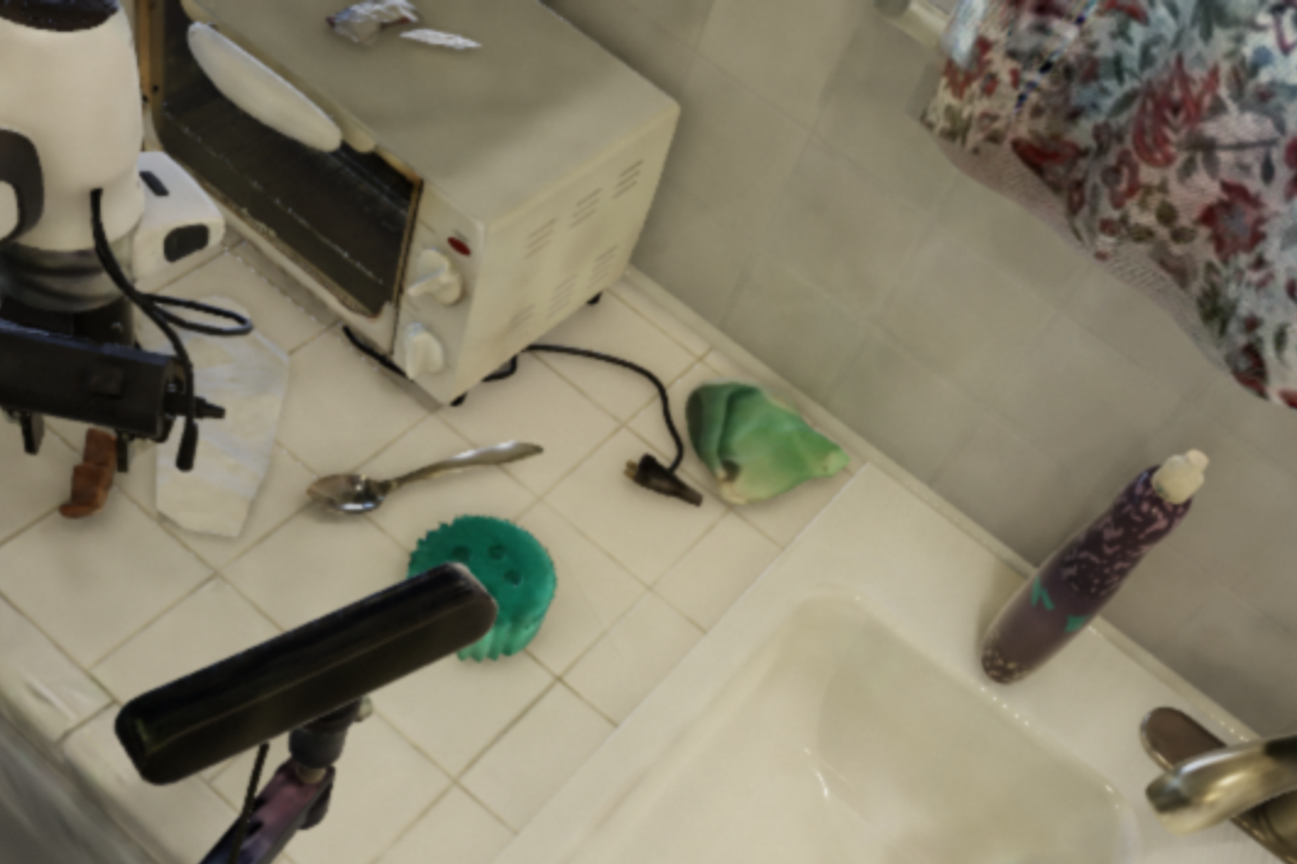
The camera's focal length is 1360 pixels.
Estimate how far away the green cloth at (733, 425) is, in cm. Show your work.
Actual size ≈ 12.2 cm
Edges: (694, 386), (794, 486)
Size in pixels = √((794 - 694)² + (486 - 386)²) = 141 px
Distance = focal length × actual size / size in pixels = 1360 × 12.2 / 141 = 117.7 cm
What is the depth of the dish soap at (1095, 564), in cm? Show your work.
Actual size ≈ 5.0 cm
Edges: (1069, 538), (1120, 589)
Size in pixels = √((1120 - 1069)² + (589 - 538)²) = 72 px
Distance = focal length × actual size / size in pixels = 1360 × 5.0 / 72 = 94.4 cm
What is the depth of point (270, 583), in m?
0.946
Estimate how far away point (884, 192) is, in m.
0.991
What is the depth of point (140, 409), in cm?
72.5
